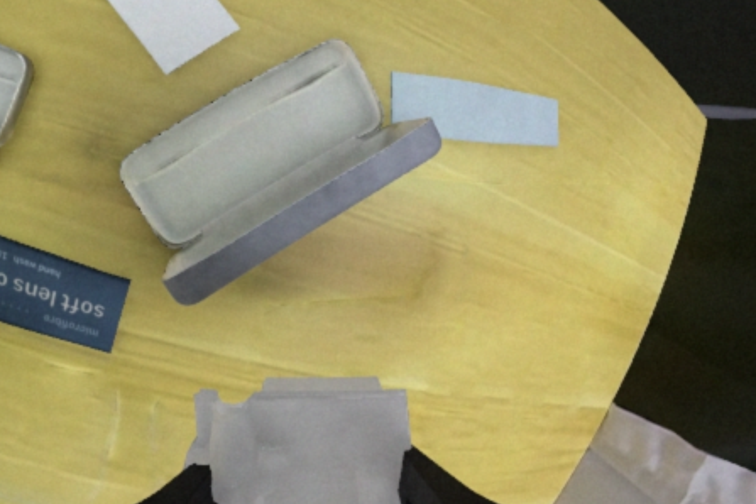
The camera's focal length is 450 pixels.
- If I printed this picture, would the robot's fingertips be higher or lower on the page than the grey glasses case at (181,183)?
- Lower
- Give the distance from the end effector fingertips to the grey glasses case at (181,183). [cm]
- 19.9 centimetres
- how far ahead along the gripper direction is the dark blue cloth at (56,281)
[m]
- 0.153 metres
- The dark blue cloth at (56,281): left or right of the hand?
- Left
